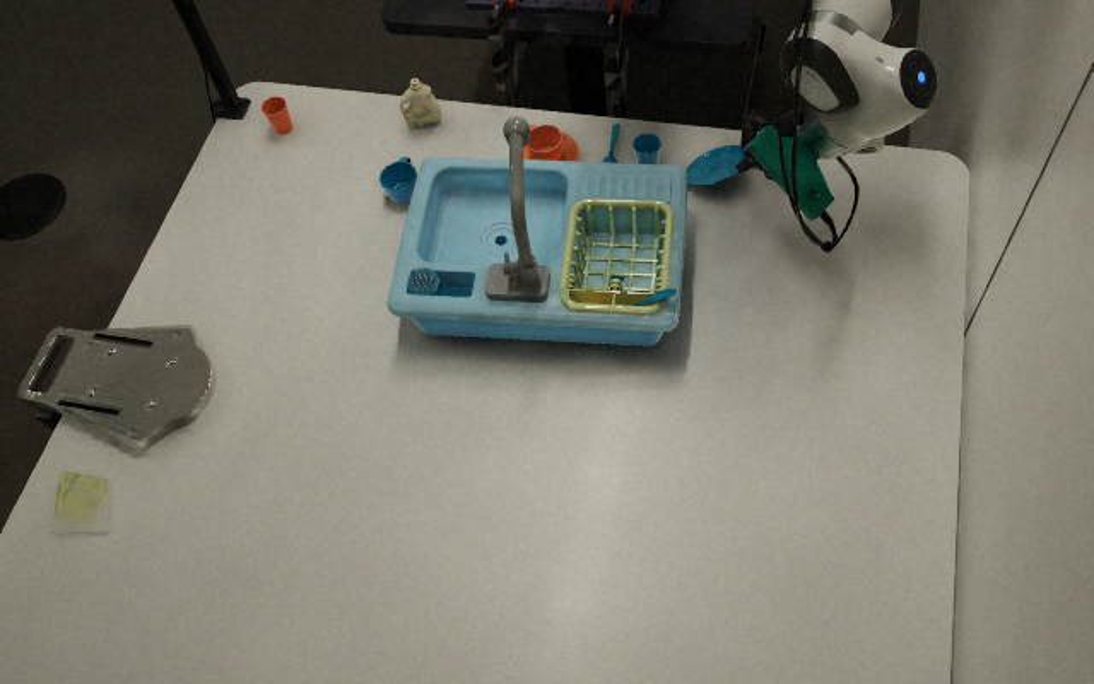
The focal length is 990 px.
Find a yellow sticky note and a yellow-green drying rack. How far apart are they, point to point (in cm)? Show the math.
Yellow sticky note: pixel (79, 501), depth ≈ 132.5 cm
Yellow-green drying rack: pixel (597, 298), depth ≈ 130.7 cm
Difference in the image plane ≈ 74.4 cm
Depth difference = 132.5 − 130.7 = 1.8 cm
Straight-line distance = √(difference in the image plane² + depth difference²) = √(74.4² + 1.8²) = 74.4 cm
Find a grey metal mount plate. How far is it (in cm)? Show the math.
Pixel: (142, 395)
Edges: (17, 390), (216, 387)
Size in pixels = √((216 − 17)² + (390 − 387)²) = 199 px
Real size ≈ 29.1 cm
Distance = focal length × real size / size in pixels = 990 × 29.1 / 199 = 144.8 cm
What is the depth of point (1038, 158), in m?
1.079
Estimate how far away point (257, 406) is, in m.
1.376
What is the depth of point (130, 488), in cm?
133.1
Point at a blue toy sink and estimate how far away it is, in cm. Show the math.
Pixel: (450, 197)
Edges: (407, 213), (685, 230)
Size in pixels = √((685 − 407)² + (230 − 213)²) = 279 px
Real size ≈ 39.0 cm
Distance = focal length × real size / size in pixels = 990 × 39.0 / 279 = 138.4 cm
